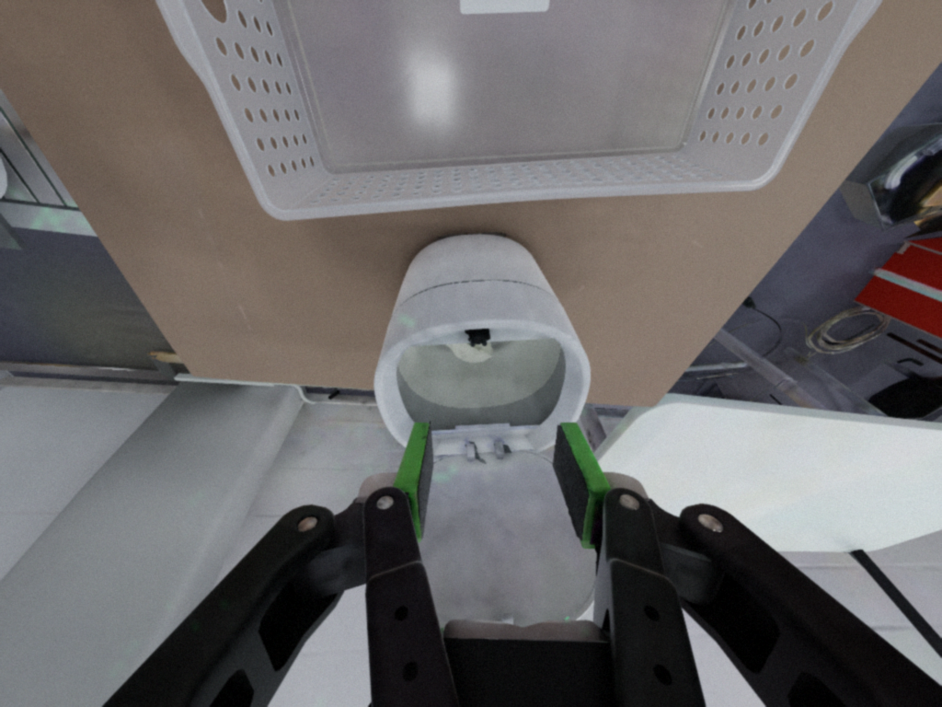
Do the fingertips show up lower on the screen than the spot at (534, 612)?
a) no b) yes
a
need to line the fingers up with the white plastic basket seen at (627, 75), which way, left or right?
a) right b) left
a
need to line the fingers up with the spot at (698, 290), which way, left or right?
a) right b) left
a
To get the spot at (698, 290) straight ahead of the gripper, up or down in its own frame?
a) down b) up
b
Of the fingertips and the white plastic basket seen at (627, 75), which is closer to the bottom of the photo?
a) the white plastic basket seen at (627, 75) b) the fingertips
b
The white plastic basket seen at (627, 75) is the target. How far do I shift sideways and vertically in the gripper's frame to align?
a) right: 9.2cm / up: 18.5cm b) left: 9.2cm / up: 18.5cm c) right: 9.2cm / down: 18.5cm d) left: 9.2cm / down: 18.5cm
a
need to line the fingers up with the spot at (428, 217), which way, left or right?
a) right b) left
b
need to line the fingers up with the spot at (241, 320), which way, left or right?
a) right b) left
b
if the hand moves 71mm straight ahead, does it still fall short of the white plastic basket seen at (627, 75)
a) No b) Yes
b
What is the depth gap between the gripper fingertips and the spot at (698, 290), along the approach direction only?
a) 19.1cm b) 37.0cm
a
